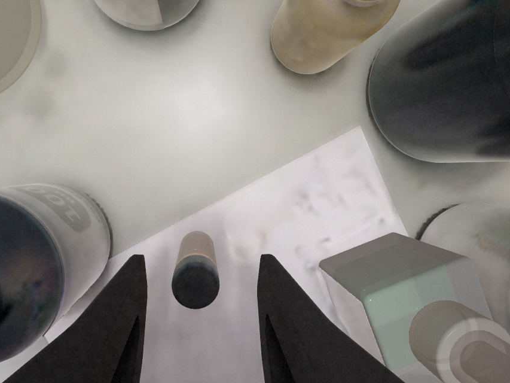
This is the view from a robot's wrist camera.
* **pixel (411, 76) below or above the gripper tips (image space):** above
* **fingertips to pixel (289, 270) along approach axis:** 50mm
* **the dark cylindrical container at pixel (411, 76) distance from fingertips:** 96mm
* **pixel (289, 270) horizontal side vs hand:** right
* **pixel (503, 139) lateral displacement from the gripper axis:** right 83mm
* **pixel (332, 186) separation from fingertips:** 91mm
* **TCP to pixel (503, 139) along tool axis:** 22mm
